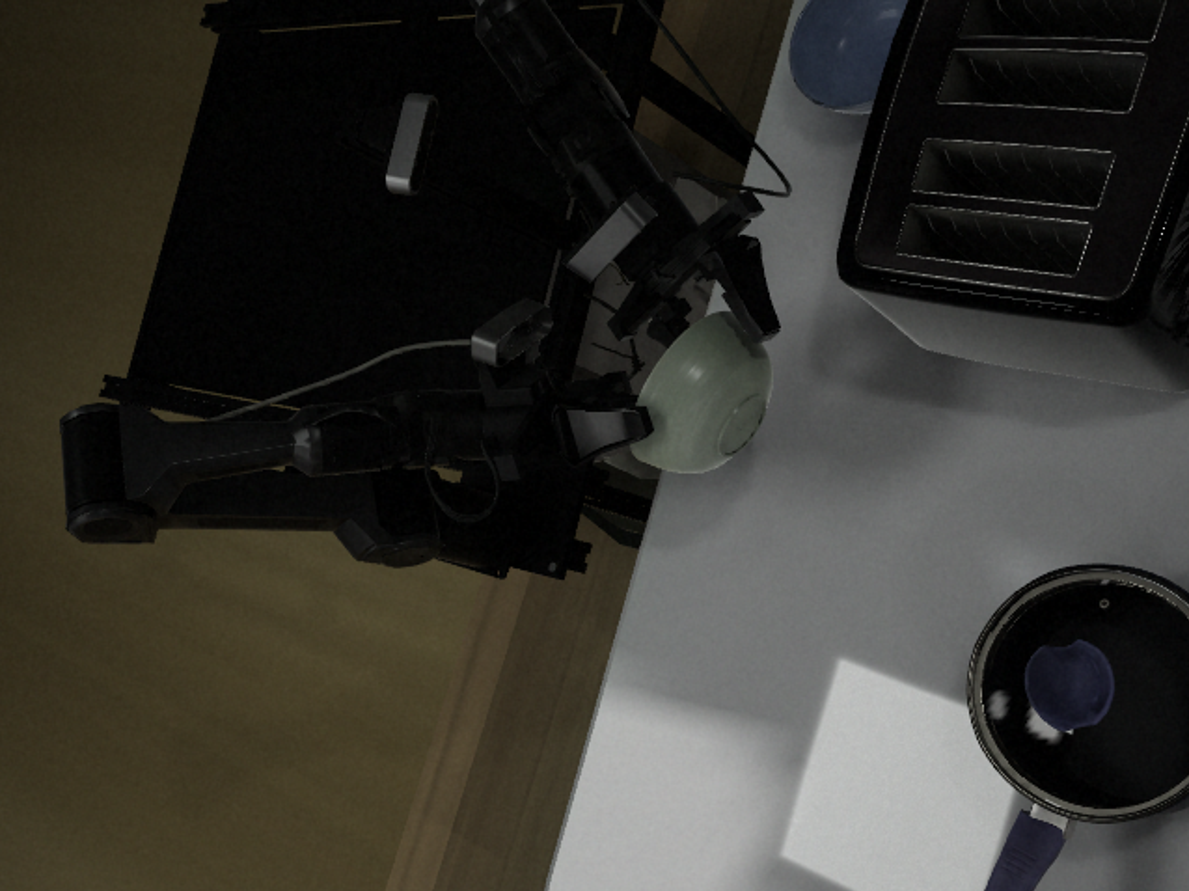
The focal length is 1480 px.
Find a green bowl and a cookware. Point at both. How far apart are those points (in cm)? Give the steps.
Green bowl: pixel (716, 409), depth ≈ 105.8 cm
Cookware: pixel (1104, 726), depth ≈ 93.4 cm
Gap across the image ≈ 30.6 cm
Depth gap = 105.8 - 93.4 = 12.4 cm
Distance = √(gap across the image² + depth gap²) = √(30.6² + 12.4²) = 33.0 cm
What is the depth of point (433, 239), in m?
1.654
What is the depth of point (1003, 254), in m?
1.041
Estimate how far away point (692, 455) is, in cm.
107.9
